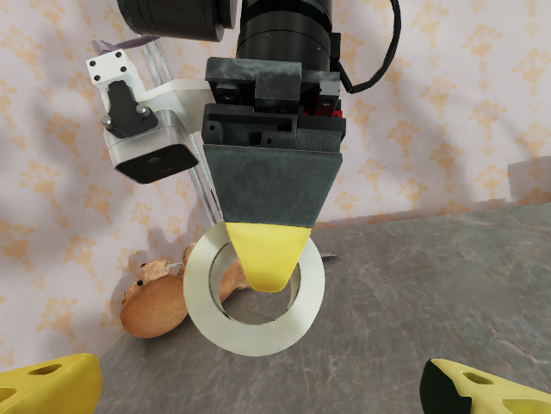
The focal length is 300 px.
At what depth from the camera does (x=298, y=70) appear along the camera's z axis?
12.9cm

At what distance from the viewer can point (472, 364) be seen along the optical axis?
29.5cm

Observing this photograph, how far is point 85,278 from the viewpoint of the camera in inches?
19.37

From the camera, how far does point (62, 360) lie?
7.8 centimetres

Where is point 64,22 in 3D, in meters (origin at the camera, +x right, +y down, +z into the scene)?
(-0.363, -0.316, 0.521)

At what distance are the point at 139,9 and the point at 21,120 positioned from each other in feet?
1.279

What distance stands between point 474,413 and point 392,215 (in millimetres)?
654

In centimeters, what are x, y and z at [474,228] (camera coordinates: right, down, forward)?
(33.3, 3.7, 50.7)

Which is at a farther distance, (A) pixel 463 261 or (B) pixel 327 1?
(A) pixel 463 261

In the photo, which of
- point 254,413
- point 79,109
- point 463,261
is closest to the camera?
point 254,413

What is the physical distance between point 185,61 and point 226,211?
0.687m

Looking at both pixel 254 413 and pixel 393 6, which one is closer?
pixel 393 6

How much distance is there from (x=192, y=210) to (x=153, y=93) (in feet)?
2.067

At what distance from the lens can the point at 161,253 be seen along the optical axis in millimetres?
651

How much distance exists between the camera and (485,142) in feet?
1.883

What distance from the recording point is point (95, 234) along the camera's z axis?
0.518 m

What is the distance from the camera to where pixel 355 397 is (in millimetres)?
298
